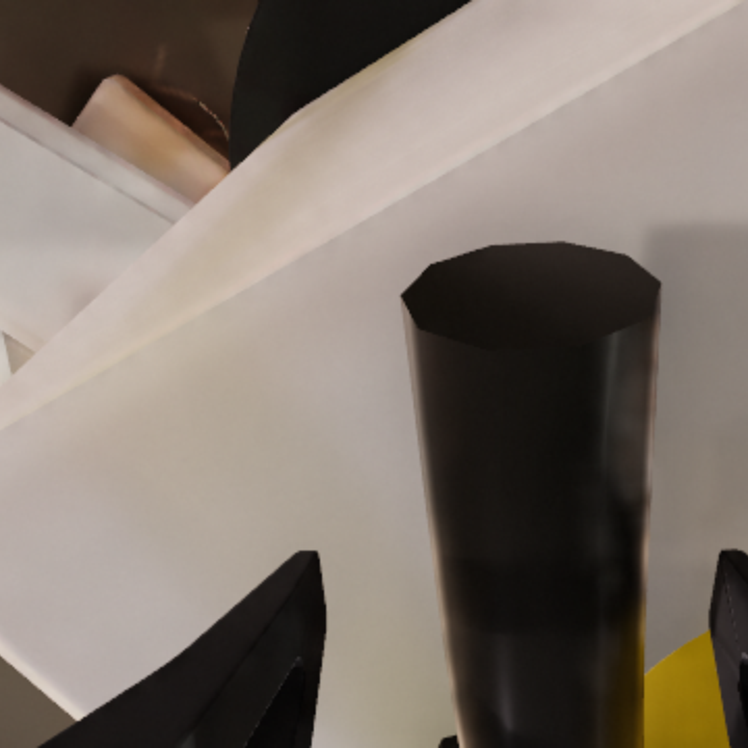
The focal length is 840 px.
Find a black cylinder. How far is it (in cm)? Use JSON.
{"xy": [532, 495], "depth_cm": 9.4}
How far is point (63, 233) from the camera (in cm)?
94.2
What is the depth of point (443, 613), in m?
0.117
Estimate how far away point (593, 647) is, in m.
0.107
